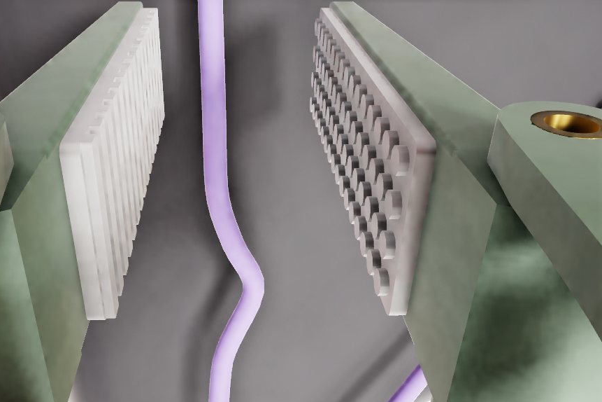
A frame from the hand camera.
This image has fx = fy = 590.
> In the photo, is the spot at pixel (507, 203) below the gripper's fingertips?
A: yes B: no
A
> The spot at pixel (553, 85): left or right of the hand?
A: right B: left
A
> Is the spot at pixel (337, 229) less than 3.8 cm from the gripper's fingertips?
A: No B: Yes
A
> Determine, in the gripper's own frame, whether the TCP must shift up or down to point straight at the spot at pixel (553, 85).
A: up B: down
B
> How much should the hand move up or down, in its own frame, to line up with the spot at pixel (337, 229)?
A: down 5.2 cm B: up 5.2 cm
A
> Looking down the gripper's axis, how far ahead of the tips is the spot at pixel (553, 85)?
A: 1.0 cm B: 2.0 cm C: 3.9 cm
C
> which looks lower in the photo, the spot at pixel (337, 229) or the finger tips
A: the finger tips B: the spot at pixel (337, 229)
B
